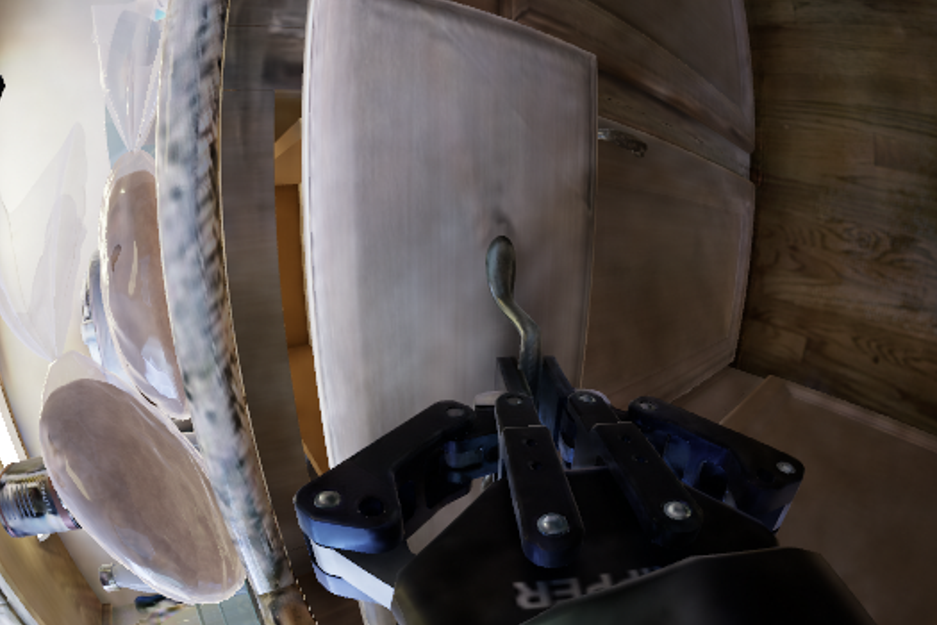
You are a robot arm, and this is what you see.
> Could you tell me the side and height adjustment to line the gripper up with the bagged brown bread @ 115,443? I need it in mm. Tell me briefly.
Shift 251 mm to the left and 59 mm down.
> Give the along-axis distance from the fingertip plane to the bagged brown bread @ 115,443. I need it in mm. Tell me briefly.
Roughly 23 mm ahead of the tips.
